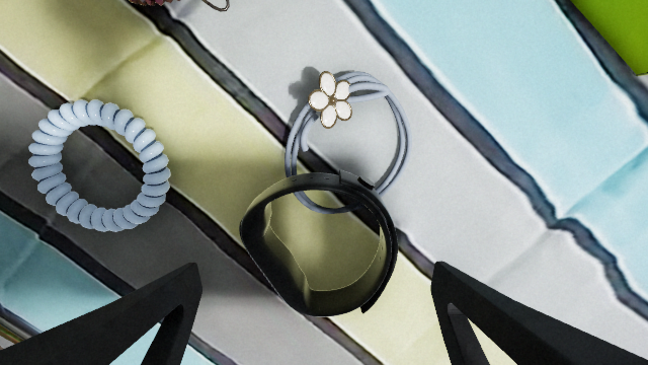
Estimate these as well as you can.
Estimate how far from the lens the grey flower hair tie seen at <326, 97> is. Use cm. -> Approximately 10.3 cm
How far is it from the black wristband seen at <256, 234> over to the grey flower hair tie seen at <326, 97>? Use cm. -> Approximately 5.5 cm
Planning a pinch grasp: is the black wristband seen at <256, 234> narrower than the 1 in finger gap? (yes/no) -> No
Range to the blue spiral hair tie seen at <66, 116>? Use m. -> Approximately 0.109 m
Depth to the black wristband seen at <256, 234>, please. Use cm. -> Approximately 10.9 cm
